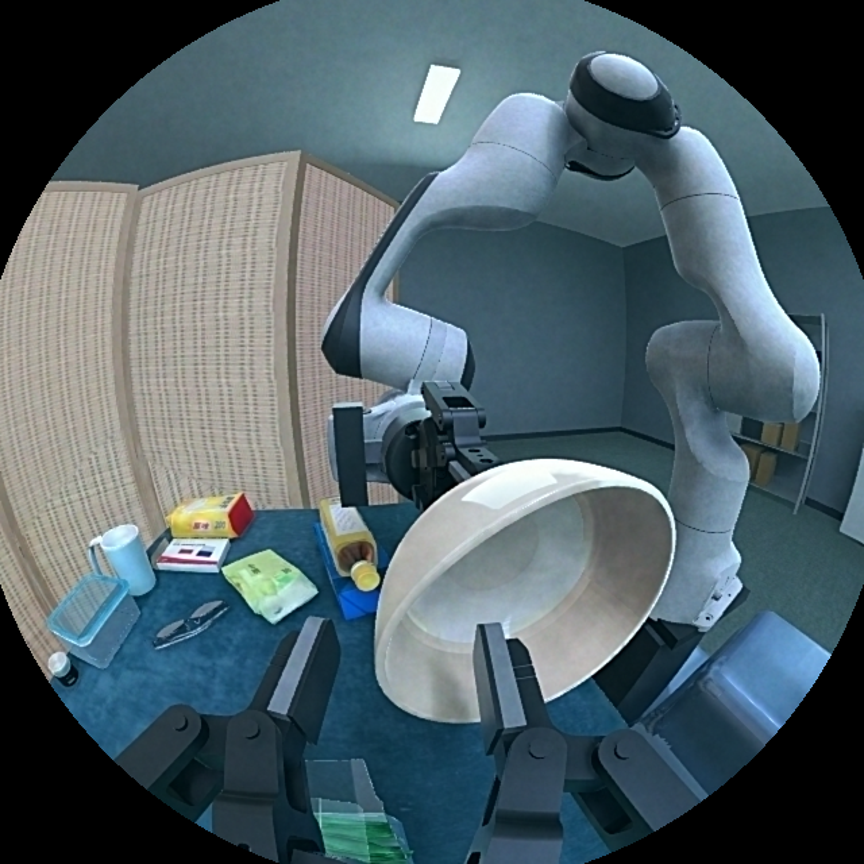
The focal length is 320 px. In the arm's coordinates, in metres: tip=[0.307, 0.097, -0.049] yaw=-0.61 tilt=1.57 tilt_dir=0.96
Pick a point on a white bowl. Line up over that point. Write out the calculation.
White bowl: pixel (589, 575)
Spot straight below the gripper: (407, 689)
Offset right in the picture ≈ 0.084 m
Offset up in the picture ≈ 0.046 m
Picture right, in the arm's axes = (cos(yaw), sin(yaw)) = (cos(-0.61), sin(-0.61)) = (0.820, -0.573)
Picture up, in the arm's axes = (-sin(yaw), cos(yaw)) = (0.573, 0.820)
Move = offset right * picture right + offset up * picture up = 0.084 * (0.820, -0.573) + 0.046 * (0.573, 0.820) = (0.095, -0.010) m
New position = tip + move = (0.307, 0.097) + (0.095, -0.010) = (0.402, 0.087) m
Distance to move = sqrt(0.095^2 + (-0.010)^2) = 0.096 m
Lined up already (within 0.02 m)? 0.096 >= 0.02, so no
